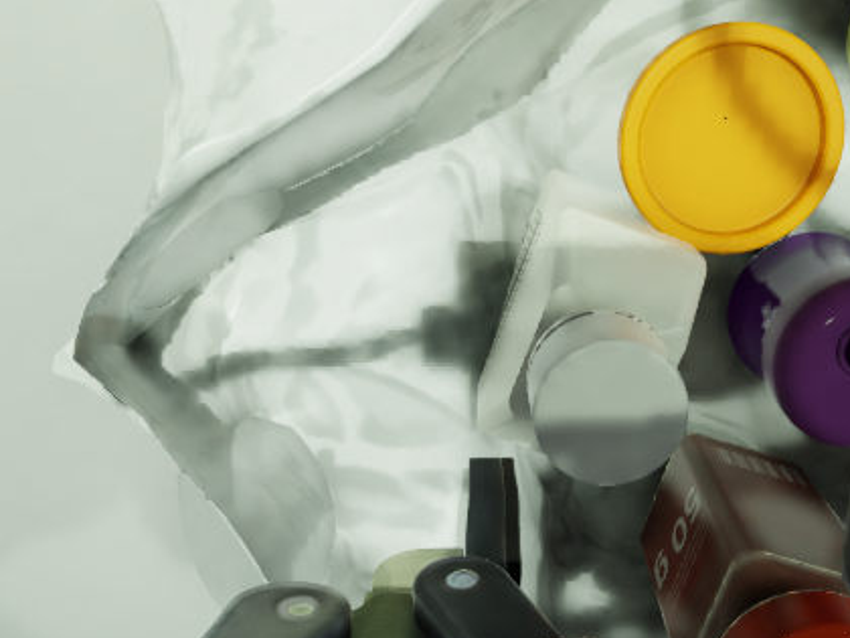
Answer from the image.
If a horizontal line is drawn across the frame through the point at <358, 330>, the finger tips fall below it.
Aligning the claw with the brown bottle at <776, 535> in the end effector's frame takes 4cm to the right and 4cm down.
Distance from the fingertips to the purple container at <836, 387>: 10cm.
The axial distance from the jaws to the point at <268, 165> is 7cm.
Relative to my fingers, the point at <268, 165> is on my left.
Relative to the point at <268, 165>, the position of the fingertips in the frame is lower.
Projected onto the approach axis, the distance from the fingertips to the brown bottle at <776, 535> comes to 8cm.
